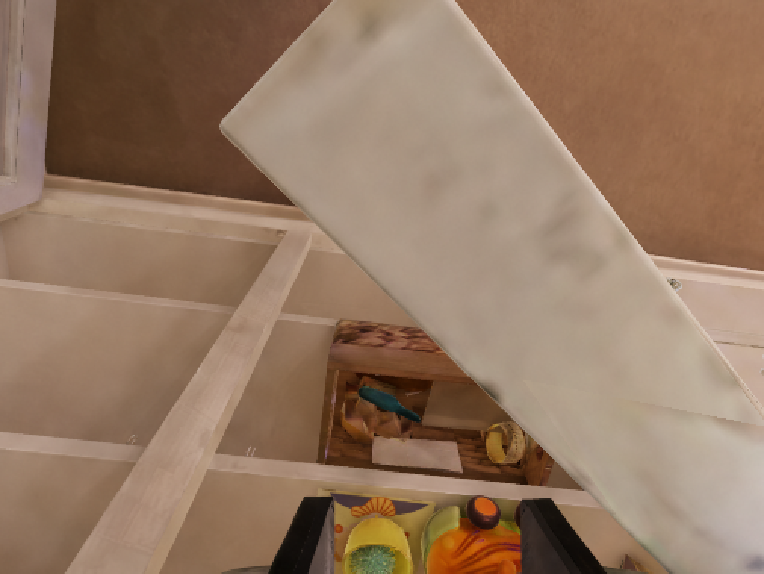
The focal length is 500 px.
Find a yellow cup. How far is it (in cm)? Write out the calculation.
Location: (400, 545)
Opposite edges: (346, 544), (412, 566)
Span in pixels = sqrt((412 - 346)^2 + (566 - 544)^2) = 70 px
Physical span: about 5.8 cm
Depth = focal length * physical span / span in pixels = 500 * 5.8 / 70 = 41.4 cm
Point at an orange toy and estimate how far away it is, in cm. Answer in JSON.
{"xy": [457, 571], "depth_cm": 39.8}
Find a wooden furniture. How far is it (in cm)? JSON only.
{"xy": [732, 312], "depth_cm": 84.1}
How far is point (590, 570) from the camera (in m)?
0.087
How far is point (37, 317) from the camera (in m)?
0.680
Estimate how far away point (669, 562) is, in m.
0.075
